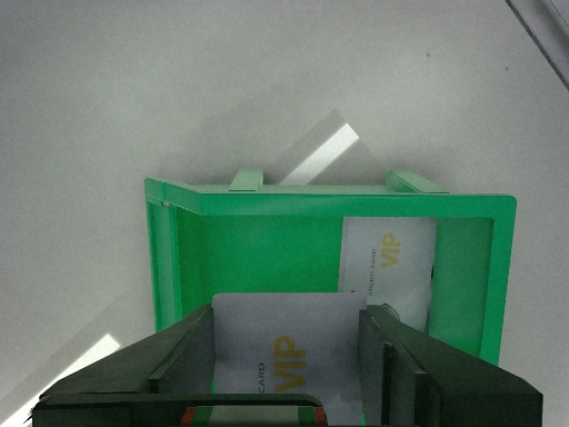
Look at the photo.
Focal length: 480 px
- The point at x=509, y=347 — depth in centimetres?
- Around 31.9 cm.
- Under 40 cm from the camera, the point at x=9, y=21? (yes/no)
- Yes.
- Which would the camera see as farther away: the point at x=50, y=287 or the point at x=378, y=359?
- The point at x=50, y=287.
- Farther one, the point at x=416, y=347 or the point at x=548, y=288?
- The point at x=548, y=288.
- Looking at this photo, what's the depth of the point at x=36, y=356 in centimetres?
- Around 31.6 cm.
- I want to know how far the point at x=416, y=347 is from the point at x=378, y=359. Report lengths in centimetres.
- Around 1.4 cm.
